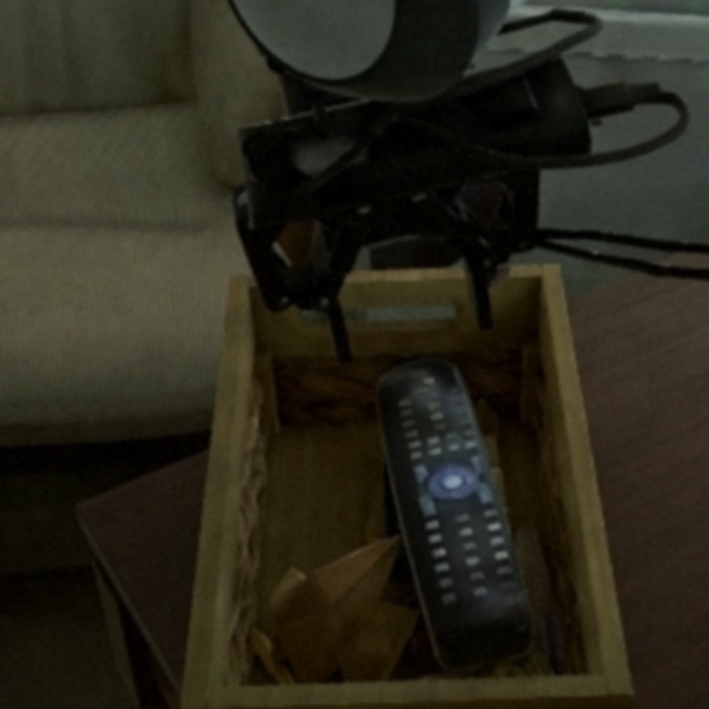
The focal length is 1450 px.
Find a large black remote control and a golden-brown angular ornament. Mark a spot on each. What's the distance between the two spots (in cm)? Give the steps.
Large black remote control: pixel (428, 449), depth ≈ 78.8 cm
Golden-brown angular ornament: pixel (321, 636), depth ≈ 72.1 cm
Difference across the image ≈ 10.1 cm
Depth difference = 78.8 - 72.1 = 6.7 cm
Distance = sqrt(difference across the image^2 + depth difference^2) = sqrt(10.1^2 + 6.7^2) = 12.1 cm
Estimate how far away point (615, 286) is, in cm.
103.2
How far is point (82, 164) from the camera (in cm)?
141.0
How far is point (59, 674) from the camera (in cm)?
149.2
